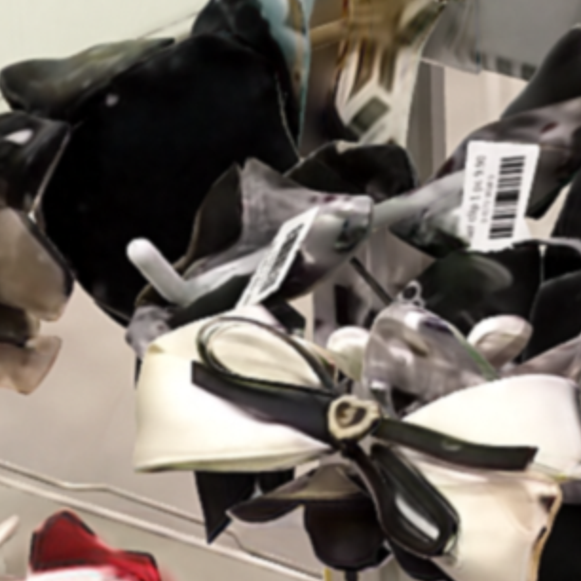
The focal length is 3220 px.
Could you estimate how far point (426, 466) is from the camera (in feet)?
2.115

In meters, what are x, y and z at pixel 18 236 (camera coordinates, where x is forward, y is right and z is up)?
(0.815, -0.069, 0.014)

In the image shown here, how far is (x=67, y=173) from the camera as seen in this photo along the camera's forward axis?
0.835m

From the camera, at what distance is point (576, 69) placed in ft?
2.857

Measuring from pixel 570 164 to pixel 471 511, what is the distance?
0.662ft

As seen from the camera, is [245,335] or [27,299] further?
[27,299]

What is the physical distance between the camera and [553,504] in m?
0.630

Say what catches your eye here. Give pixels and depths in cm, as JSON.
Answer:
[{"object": "black bows", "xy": [555, 131], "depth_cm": 82.2}, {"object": "hair accessory", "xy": [29, 272], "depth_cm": 81.7}]

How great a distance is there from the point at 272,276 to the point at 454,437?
0.085 m

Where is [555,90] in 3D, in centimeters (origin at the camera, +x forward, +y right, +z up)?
(86.5, 7.1, 5.4)

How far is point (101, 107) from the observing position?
0.839 meters

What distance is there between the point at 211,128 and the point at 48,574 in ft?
2.738

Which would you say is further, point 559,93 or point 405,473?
point 559,93

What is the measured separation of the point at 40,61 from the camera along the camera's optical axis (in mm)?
871

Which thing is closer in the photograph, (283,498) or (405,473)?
(405,473)

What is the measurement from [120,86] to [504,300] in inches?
5.01

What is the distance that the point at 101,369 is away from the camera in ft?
7.376

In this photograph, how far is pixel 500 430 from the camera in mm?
639
